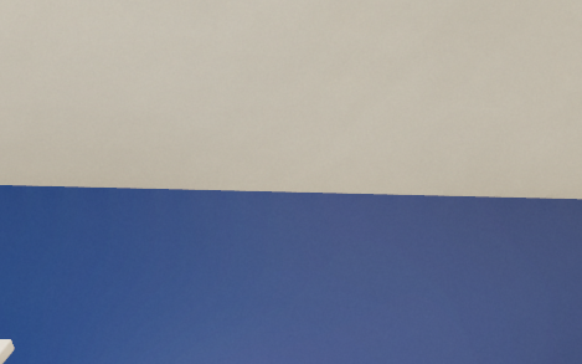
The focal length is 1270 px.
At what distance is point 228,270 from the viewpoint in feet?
3.452

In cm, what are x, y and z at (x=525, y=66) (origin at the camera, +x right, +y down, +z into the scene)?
(20.6, -10.1, 115.9)

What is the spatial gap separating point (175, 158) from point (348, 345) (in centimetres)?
25.9

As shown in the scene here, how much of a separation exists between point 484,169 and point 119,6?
380 mm

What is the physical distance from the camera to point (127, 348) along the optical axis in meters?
0.941

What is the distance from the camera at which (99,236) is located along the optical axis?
42.04 inches

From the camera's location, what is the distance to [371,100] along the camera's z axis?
1.146 meters

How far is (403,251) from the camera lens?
1.117 m

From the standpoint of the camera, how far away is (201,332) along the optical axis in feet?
3.189

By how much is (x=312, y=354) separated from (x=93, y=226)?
23.5cm

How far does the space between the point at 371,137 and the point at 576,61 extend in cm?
19.1

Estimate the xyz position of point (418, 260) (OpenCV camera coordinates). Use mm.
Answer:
(110, 68, 1108)

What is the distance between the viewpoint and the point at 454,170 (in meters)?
1.202

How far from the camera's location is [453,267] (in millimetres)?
1106

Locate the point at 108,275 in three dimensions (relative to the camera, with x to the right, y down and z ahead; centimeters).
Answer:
(-14.8, 7.5, 102.0)

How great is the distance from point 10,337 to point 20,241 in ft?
0.432

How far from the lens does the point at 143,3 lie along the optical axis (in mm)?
1057
